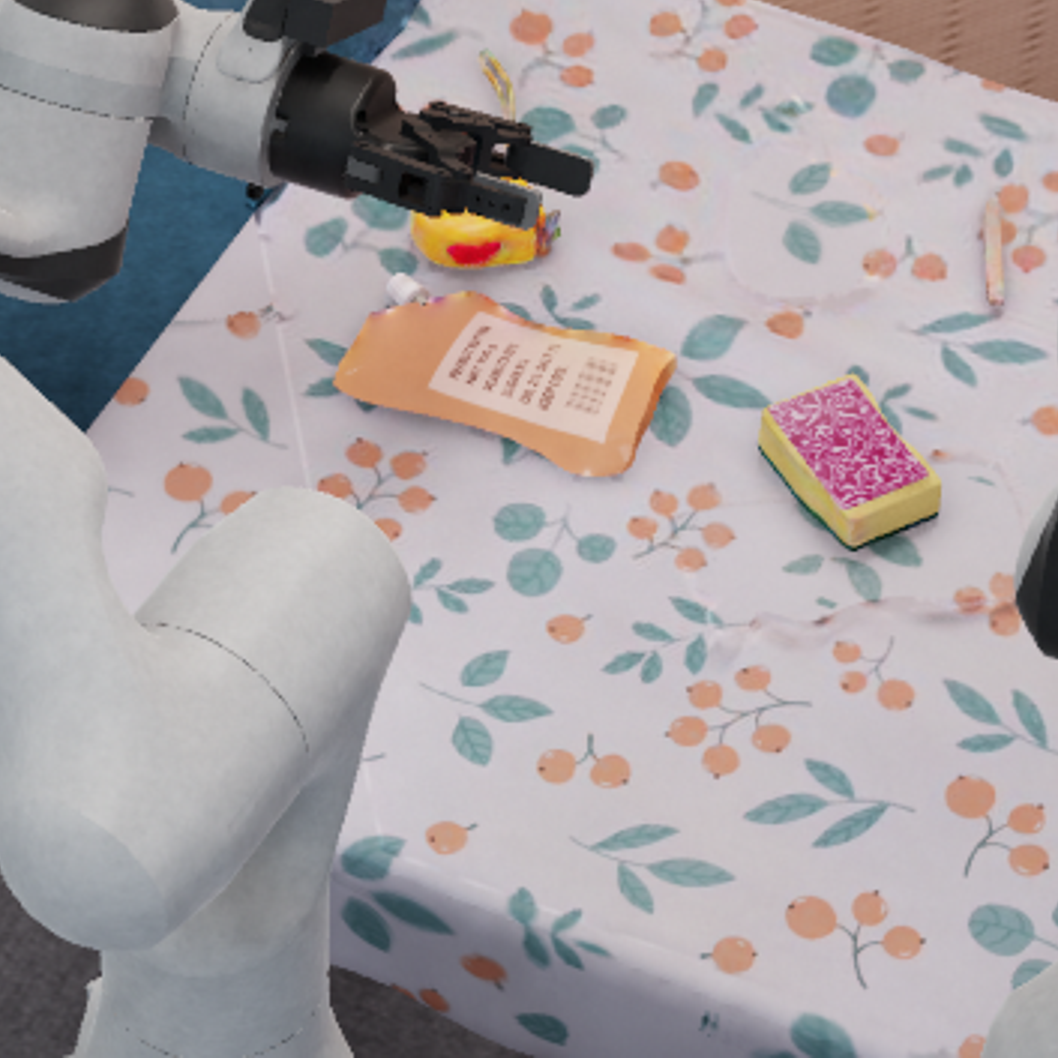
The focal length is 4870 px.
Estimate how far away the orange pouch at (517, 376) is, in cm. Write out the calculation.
Real size: about 18.5 cm
Opposite edges: (363, 325), (649, 421)
Size in pixels = sqrt((649 - 363)^2 + (421 - 325)^2) = 302 px
Depth = focal length * real size / size in pixels = 4870 * 18.5 / 302 = 298.3 cm
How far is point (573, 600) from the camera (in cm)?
273.6
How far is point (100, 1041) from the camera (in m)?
2.37
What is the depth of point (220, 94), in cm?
265.7
